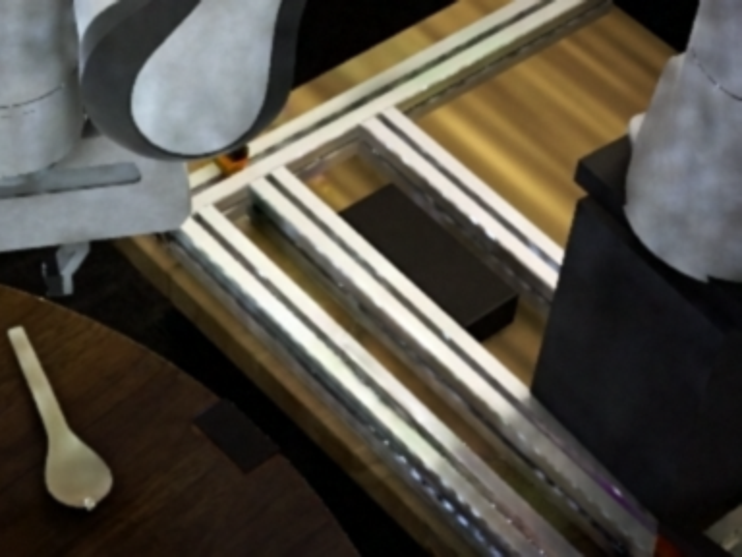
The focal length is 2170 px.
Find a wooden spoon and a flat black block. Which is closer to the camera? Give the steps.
Wooden spoon: at (66, 476), depth ≈ 127.0 cm
Flat black block: at (391, 211), depth ≈ 172.1 cm
Depths: 127.0 < 172.1
Closer to the camera: wooden spoon
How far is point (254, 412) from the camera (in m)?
2.68
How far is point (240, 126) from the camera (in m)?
1.02
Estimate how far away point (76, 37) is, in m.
1.11
